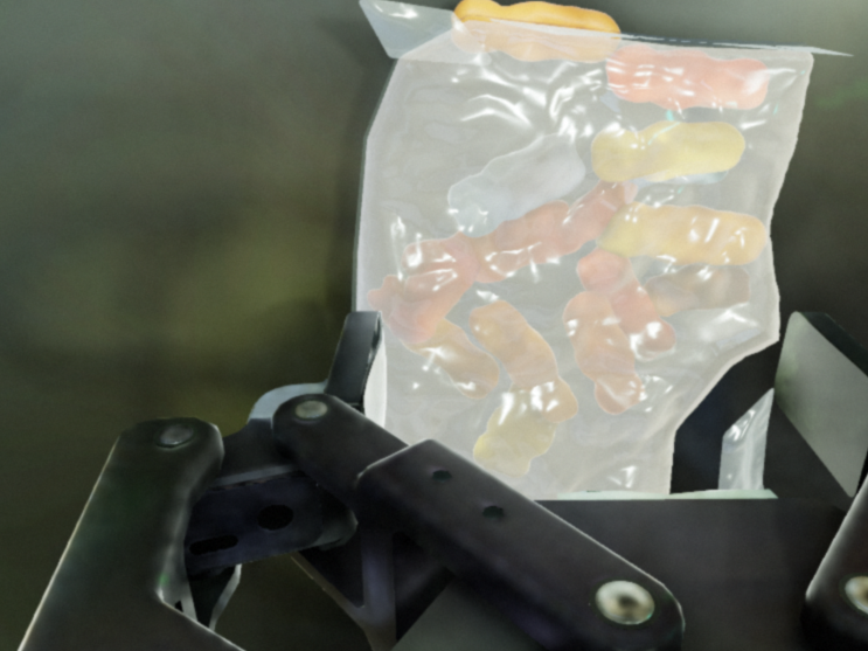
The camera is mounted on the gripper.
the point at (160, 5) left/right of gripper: left
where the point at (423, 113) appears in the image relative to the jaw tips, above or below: above
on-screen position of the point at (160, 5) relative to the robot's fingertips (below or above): above
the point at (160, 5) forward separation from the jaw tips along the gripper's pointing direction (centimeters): 0.8
